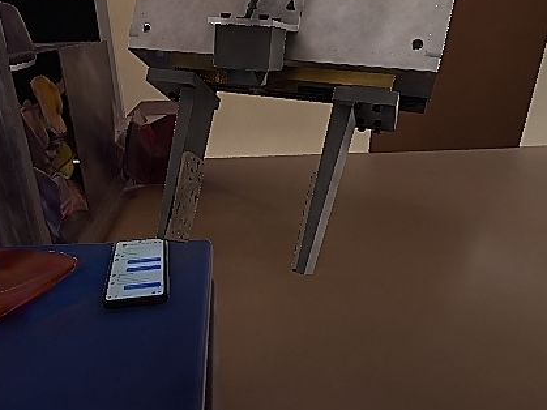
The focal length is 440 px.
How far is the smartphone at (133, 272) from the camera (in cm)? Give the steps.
Real size ≈ 8.2 cm
Edges: (107, 272), (168, 272)
Size in pixels = 168 − 107 = 61 px
Depth = focal length × real size / size in pixels = 440 × 8.2 / 61 = 59.1 cm
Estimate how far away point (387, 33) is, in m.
0.182
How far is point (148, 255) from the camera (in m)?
0.621
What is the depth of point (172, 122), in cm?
199.1
